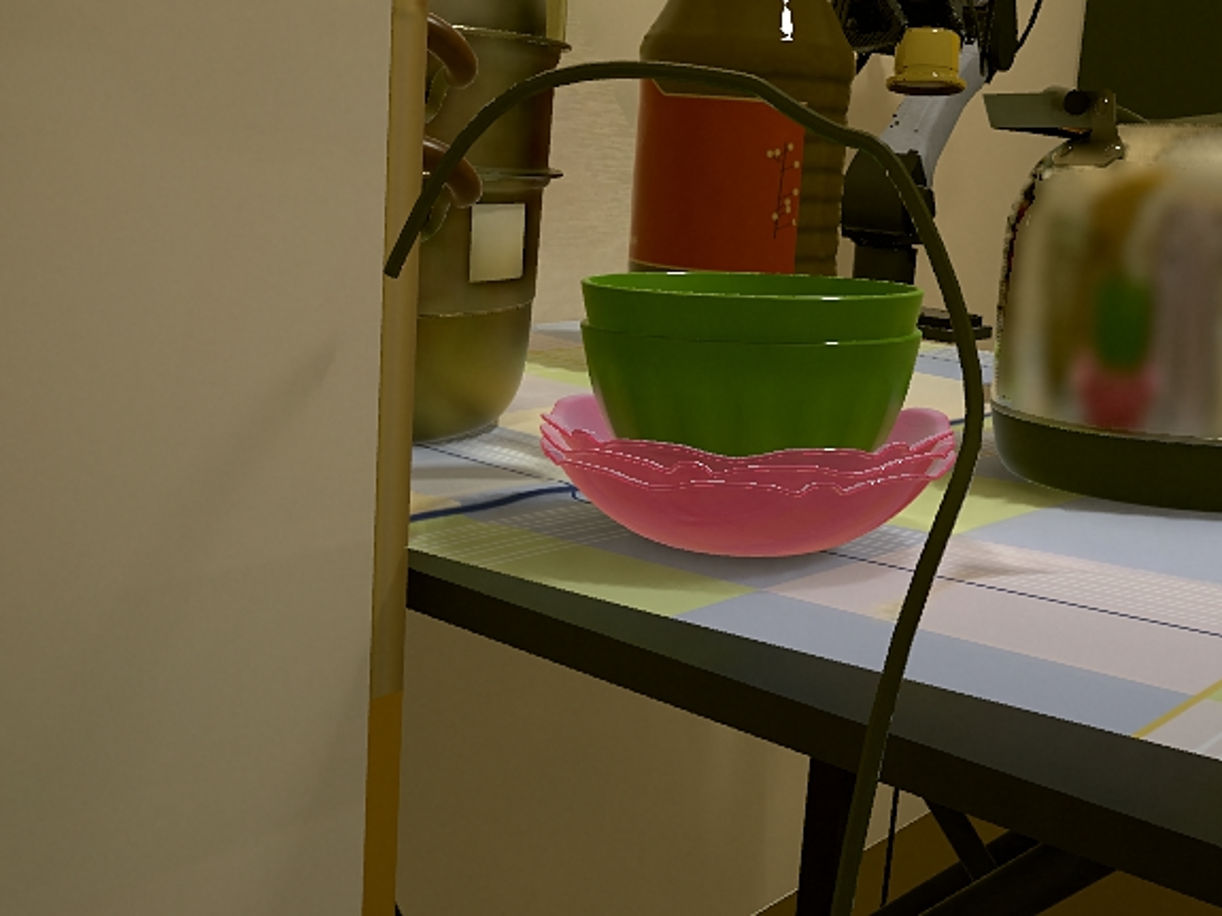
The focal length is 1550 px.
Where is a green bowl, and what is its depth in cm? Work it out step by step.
Pixel: (880, 311)
Edges: (584, 307), (920, 307)
Size in pixels = 920 - 584 = 336 px
True size ≈ 14.0 cm
Distance = focal length × true size / size in pixels = 1550 × 14.0 / 336 = 64.6 cm
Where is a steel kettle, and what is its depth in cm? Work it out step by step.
Pixel: (1161, 364)
Edges: (1170, 119), (1170, 510)
Size in pixels = 510 - 119 = 391 px
True size ≈ 20.0 cm
Distance = focal length × true size / size in pixels = 1550 × 20.0 / 391 = 79.3 cm
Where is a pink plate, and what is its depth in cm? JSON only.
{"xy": [829, 506], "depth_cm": 61.5}
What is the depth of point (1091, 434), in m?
0.794
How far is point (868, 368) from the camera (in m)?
0.625
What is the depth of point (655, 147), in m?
1.098
